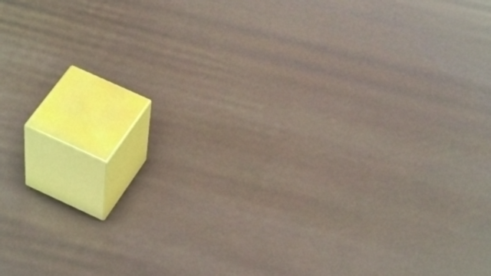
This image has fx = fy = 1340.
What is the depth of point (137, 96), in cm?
41.7
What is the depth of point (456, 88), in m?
0.477
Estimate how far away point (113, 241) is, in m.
0.420
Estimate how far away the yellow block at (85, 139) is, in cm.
42.6
